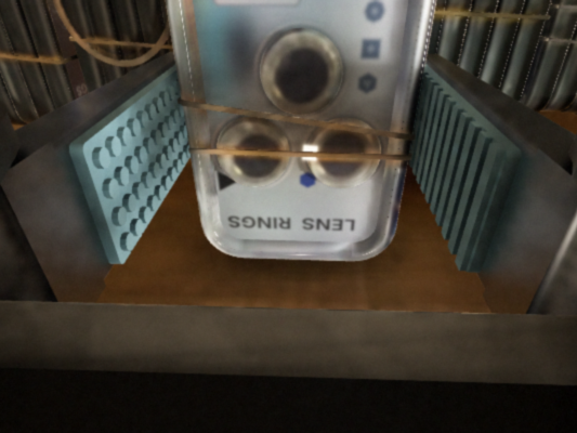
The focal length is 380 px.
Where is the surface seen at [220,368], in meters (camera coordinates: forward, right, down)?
(0.023, -0.004, 0.009)

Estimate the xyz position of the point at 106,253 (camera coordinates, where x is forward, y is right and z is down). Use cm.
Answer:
(6.4, -3.0, 0.6)

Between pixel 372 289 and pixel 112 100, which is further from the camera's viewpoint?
pixel 372 289

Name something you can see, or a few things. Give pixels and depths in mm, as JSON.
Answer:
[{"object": "loose beige rubber band", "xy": [77, 38], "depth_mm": 149}]

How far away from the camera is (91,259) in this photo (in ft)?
0.196

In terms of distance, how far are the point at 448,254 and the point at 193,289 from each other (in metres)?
0.087

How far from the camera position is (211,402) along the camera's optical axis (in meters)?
0.020

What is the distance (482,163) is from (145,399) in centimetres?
5.5

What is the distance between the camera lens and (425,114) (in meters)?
0.083

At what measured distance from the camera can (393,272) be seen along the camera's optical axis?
125mm

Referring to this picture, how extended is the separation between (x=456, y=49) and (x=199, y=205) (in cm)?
10.6

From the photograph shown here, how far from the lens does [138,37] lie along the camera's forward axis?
0.490 feet

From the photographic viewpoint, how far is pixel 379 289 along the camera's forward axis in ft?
0.390

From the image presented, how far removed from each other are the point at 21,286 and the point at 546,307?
6.6 centimetres

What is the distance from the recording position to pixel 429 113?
0.081 metres

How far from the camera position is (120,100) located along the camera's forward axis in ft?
0.223

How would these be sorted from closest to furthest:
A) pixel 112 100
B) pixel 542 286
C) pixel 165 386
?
pixel 165 386 → pixel 542 286 → pixel 112 100

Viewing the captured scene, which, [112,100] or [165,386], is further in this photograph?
[112,100]
